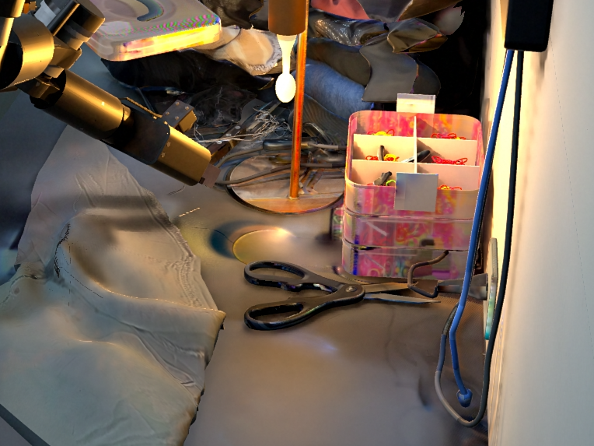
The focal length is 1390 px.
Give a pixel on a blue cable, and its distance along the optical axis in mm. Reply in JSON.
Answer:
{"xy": [463, 395], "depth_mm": 1314}

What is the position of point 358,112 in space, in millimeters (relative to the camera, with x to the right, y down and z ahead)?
(72, -128, 1607)

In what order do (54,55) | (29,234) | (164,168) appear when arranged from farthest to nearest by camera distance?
(29,234) > (164,168) > (54,55)

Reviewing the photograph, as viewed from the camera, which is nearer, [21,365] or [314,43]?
[21,365]

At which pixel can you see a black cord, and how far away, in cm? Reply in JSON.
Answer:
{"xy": [269, 170], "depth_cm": 168.3}

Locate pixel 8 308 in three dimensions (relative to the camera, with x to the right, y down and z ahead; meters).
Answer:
(-0.299, 0.089, 1.437)

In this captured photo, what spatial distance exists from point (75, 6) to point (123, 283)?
0.335 metres

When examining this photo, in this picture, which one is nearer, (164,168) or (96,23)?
(96,23)

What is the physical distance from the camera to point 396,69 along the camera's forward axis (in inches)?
66.63

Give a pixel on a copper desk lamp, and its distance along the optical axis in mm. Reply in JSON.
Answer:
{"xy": [306, 195], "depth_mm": 1662}

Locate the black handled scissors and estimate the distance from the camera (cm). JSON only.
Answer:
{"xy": [312, 279], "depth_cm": 150.3}

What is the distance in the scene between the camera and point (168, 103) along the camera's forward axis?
184.7 centimetres

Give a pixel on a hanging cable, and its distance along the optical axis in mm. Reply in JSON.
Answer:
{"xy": [517, 118], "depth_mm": 1085}

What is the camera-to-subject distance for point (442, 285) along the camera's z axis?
136.8cm

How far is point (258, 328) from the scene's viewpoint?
1.436 meters

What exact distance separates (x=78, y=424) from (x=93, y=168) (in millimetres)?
495

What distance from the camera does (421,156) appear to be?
154.8 centimetres

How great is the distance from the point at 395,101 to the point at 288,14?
1.090ft

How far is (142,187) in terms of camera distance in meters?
1.666

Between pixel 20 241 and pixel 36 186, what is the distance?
0.408ft

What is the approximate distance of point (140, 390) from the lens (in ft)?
4.278

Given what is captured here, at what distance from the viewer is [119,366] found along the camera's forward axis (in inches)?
52.17
